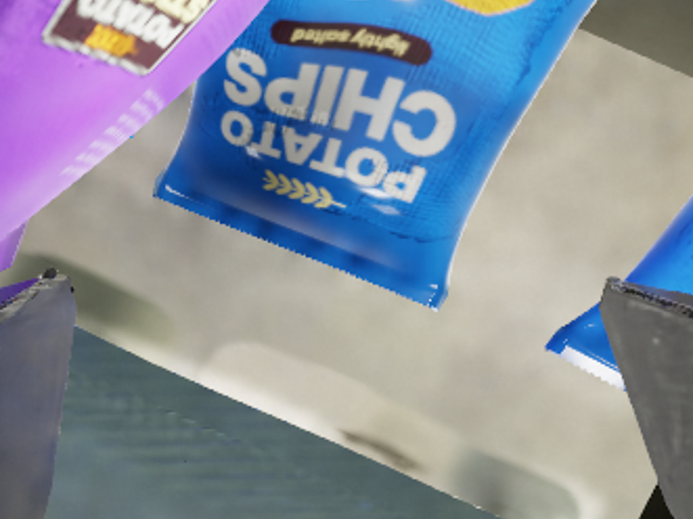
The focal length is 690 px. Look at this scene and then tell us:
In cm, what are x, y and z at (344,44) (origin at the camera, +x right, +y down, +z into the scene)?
(-0.2, -11.2, 35.9)

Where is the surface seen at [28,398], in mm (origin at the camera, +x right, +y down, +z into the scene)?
(-39, 17, 80)

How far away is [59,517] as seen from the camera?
31.1cm

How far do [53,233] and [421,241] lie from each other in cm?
29.3

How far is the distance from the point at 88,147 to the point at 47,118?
0.098 feet

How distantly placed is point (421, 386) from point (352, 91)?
279 millimetres

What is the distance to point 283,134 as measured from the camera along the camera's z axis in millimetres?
381

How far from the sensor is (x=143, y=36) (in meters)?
0.162

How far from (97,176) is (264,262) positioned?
149 millimetres

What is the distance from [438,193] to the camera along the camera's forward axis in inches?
15.61

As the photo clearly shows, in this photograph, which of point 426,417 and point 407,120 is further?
point 426,417

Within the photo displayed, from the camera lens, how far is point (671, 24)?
45.5cm

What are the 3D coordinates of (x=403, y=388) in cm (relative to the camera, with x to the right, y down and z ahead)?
(4.2, 10.2, 56.6)

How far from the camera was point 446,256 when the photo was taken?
43.6cm

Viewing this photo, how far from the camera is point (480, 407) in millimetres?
575

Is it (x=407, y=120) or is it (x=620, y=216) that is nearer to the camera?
(x=407, y=120)

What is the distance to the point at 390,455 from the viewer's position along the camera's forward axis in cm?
57.1

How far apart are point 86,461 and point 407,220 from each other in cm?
22.7

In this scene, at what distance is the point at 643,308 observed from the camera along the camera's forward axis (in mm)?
99

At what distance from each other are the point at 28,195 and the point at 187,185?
26.9 cm
